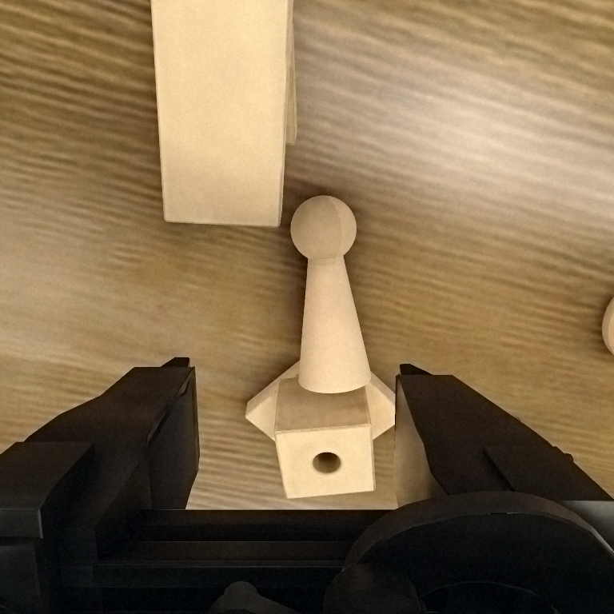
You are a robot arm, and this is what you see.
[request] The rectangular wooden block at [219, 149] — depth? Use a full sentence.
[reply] Measured from the camera, the rectangular wooden block at [219, 149] is 4.5 inches away.
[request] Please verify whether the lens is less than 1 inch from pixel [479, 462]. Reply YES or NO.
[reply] NO
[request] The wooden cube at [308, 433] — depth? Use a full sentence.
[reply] Relative to the camera, the wooden cube at [308, 433] sits at a depth of 6.2 inches.
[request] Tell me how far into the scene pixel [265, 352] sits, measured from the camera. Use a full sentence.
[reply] In camera coordinates, pixel [265, 352] has a depth of 7.5 inches.
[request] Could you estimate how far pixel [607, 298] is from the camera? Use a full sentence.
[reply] Pixel [607, 298] has a depth from the camera of 7.1 inches.
